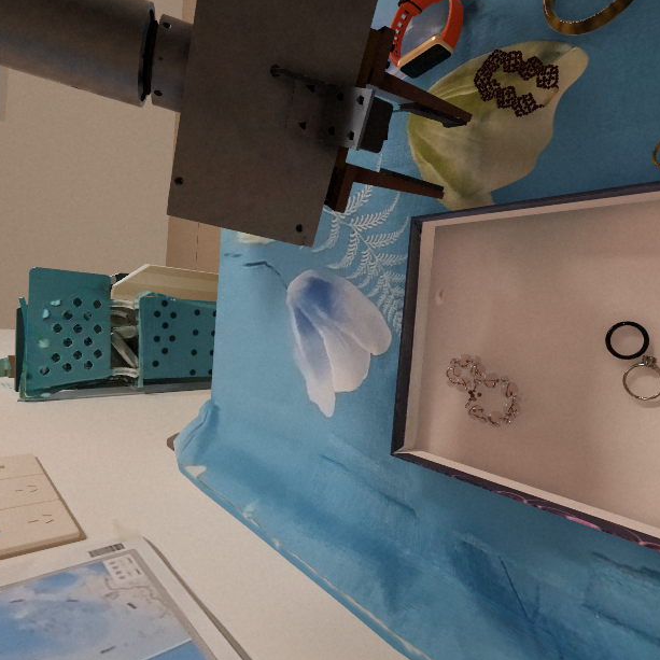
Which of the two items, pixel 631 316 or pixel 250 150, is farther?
pixel 631 316

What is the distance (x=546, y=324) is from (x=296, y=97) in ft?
0.687

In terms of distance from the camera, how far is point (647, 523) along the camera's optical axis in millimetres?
255

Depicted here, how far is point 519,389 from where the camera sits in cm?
31.4

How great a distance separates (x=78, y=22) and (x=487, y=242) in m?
0.273

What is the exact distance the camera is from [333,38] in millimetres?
229

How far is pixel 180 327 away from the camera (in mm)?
1113

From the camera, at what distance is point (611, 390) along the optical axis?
272 millimetres

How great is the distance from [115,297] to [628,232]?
3.392 ft

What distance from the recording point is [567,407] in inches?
11.41

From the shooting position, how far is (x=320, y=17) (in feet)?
0.737

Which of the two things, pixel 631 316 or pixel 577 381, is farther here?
pixel 577 381

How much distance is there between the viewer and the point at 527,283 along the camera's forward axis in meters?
0.314

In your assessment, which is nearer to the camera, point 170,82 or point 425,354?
point 170,82

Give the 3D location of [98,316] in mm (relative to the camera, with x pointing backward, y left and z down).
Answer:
(-1004, 506, -30)

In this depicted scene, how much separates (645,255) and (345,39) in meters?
0.205

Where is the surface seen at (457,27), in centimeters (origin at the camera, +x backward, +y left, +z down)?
(-35.7, -9.9, -23.6)
